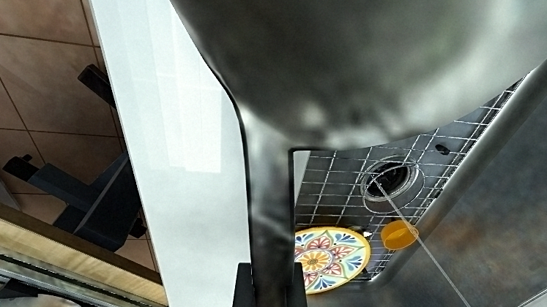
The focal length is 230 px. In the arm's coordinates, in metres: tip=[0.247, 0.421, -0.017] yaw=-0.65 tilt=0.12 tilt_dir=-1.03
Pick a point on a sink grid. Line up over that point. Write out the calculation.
Sink grid: pixel (443, 150)
Spot straight below the gripper: (261, 203)
Gap right in the image: about 0.334 m
Gap up in the image: about -0.110 m, ignoring height (the point only appears above the landing spot because of the viewpoint)
Image right, in the arm's axes = (cos(yaw), sin(yaw)) = (cos(-0.65), sin(-0.65)) = (0.796, -0.605)
Image up, in the arm's axes = (-sin(yaw), cos(yaw)) = (0.605, 0.796)
Move = gap right * image right + gap up * image up = 0.334 * (0.796, -0.605) + (-0.110) * (0.605, 0.796) = (0.199, -0.290) m
Goal = tip + move = (0.247, 0.421) + (0.199, -0.290) = (0.446, 0.131) m
Distance to move = sqrt(0.199^2 + (-0.290)^2) = 0.352 m
Lined up before moving (within 0.02 m)? 0.352 >= 0.02, so no
